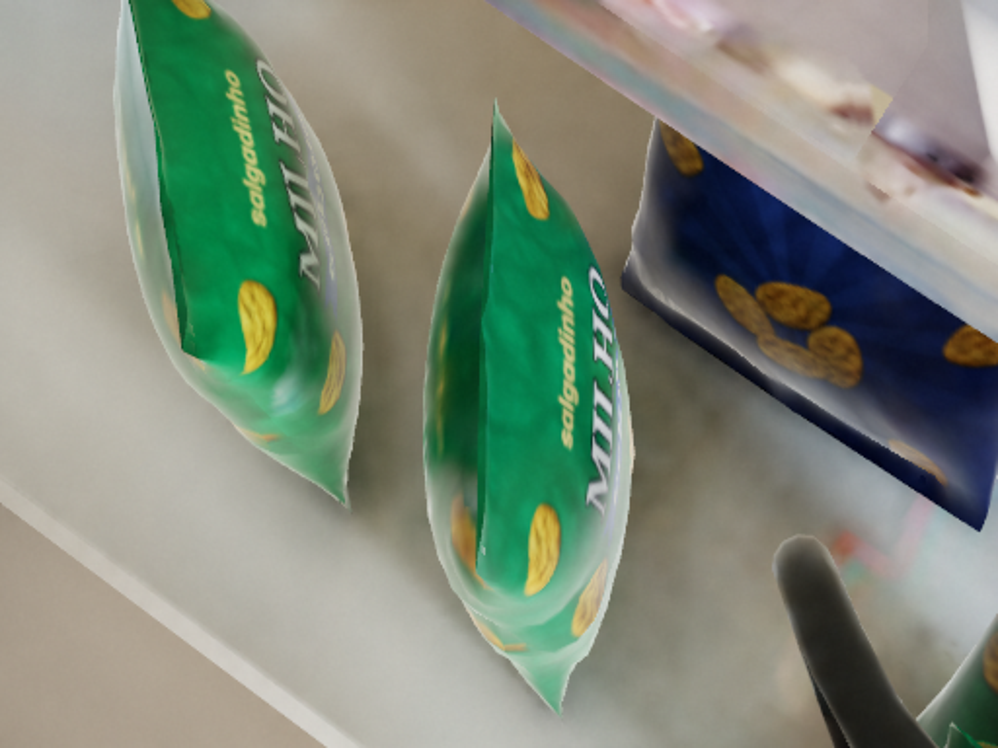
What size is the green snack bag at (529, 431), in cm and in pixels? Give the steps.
Physical size ≈ 17.4 cm
Edge pixels: (529, 158), (529, 683)
Size in pixels = 683 - 158 = 525 px
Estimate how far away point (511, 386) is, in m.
0.780
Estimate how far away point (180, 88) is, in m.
0.824
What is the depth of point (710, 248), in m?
0.915
